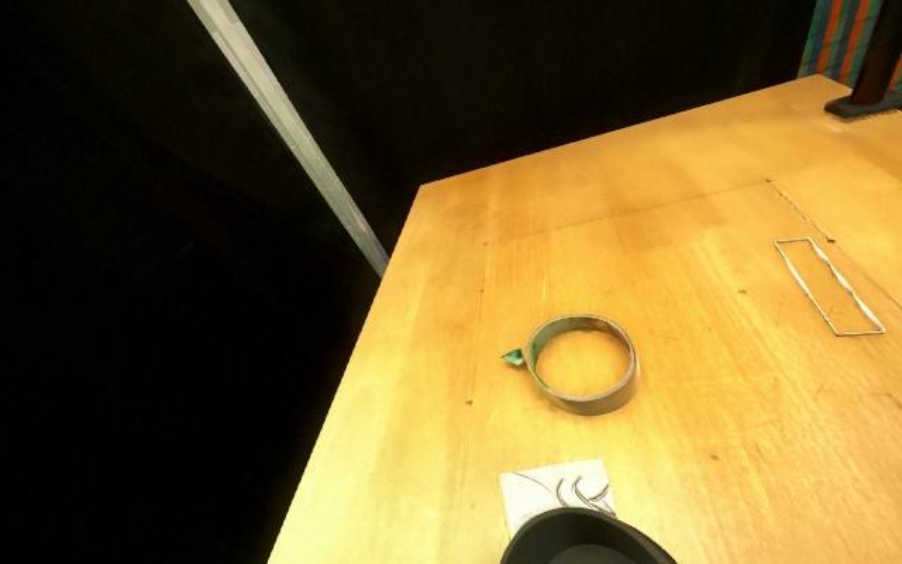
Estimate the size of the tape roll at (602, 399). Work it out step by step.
True size: about 8.4 cm
Opposite edges: (566, 314), (600, 414)
Size in pixels = sqrt((600 - 566)^2 + (414 - 314)^2) = 106 px
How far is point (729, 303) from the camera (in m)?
0.281
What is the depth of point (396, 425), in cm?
31.0
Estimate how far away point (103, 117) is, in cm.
43.8
